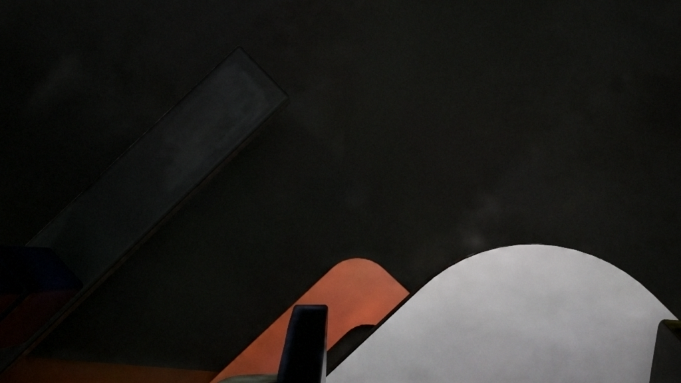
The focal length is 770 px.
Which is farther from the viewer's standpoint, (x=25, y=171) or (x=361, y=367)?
(x=25, y=171)

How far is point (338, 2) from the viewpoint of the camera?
84.6cm

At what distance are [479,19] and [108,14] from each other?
408mm

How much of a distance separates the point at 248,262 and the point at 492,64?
340mm

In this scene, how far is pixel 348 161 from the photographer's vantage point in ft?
2.718

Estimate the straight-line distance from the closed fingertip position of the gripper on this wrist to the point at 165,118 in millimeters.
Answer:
627

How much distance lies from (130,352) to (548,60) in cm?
54.8

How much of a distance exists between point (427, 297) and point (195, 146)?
0.587 m

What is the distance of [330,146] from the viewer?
830 mm

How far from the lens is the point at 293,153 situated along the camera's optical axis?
2.720 feet

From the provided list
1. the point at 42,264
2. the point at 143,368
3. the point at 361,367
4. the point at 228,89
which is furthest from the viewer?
the point at 143,368

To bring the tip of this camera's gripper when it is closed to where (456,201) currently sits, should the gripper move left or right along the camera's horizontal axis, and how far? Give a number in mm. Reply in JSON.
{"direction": "right", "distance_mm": 93}

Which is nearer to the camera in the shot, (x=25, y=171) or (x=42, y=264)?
(x=42, y=264)

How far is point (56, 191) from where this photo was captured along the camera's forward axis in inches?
32.49

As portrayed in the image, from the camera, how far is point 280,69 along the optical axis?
2.752 feet

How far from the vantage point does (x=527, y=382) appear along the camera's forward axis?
0.186 metres

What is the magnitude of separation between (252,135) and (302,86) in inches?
4.24

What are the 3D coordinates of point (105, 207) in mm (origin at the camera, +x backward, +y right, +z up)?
(-744, -227, -16)

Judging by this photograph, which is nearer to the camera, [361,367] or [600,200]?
[361,367]

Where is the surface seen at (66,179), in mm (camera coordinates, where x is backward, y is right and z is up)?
(-827, -295, 13)

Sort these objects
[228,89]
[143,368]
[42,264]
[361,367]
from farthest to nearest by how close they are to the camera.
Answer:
[143,368]
[228,89]
[42,264]
[361,367]

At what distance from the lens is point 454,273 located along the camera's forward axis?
0.620ft

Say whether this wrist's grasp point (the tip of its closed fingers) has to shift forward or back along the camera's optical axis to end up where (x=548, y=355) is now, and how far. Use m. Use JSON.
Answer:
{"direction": "forward", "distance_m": 0.021}

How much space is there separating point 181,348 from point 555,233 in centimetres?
41.5

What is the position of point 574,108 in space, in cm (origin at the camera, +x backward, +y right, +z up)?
(-83.4, 25.4, 9.0)

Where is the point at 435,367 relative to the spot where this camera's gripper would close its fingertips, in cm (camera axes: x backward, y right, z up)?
(-2.0, -0.8, -1.0)

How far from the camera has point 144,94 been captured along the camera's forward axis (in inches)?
32.91
